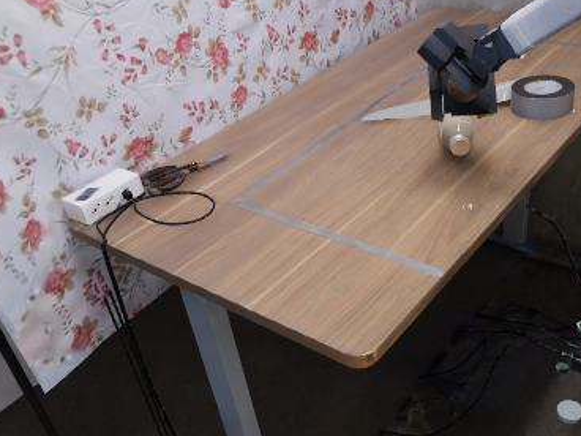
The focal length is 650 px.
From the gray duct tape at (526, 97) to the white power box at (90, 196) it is 0.92m.
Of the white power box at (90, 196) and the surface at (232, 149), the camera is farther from the surface at (232, 149).
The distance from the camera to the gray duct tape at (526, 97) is 1.37m.
